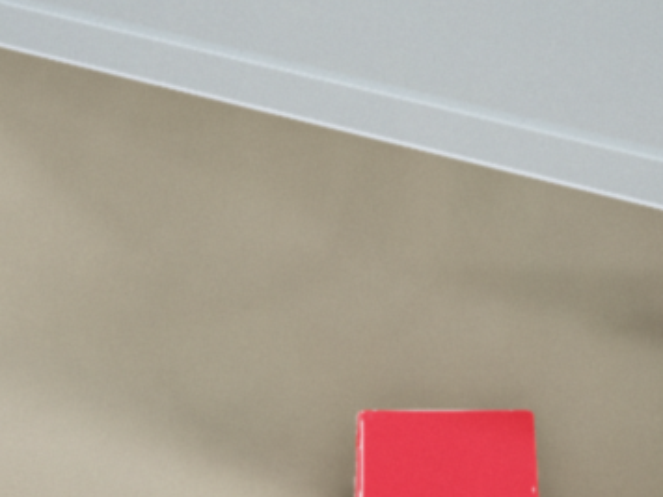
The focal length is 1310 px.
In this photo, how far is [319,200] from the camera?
1.000 ft

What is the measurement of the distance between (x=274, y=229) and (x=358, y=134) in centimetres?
3.3

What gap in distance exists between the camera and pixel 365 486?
0.752 feet

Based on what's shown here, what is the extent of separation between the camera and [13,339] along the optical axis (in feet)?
0.947

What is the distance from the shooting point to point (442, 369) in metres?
0.278

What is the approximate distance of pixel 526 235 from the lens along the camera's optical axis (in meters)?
0.296

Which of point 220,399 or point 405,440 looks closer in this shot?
point 405,440

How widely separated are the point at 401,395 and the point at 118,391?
2.34 inches

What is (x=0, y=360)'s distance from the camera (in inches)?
11.26

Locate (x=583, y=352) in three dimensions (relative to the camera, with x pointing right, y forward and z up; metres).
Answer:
(0.054, 0.278, -0.022)

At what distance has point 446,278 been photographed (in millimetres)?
291

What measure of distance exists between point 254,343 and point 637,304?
0.084 meters

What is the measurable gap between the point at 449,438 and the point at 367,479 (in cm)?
1.6

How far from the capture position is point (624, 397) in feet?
0.891

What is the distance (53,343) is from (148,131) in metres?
0.060

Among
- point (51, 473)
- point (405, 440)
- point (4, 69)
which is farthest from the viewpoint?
point (4, 69)

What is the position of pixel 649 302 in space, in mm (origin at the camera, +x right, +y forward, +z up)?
(69, 284, -12)

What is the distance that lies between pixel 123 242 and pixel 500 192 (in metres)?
0.087

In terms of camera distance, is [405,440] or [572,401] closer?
[405,440]

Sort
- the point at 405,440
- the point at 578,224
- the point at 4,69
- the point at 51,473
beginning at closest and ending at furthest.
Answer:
the point at 405,440 → the point at 51,473 → the point at 578,224 → the point at 4,69

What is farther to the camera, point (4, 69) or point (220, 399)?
point (4, 69)

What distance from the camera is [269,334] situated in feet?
0.937

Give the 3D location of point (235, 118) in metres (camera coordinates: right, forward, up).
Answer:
(-0.023, 0.320, 0.032)
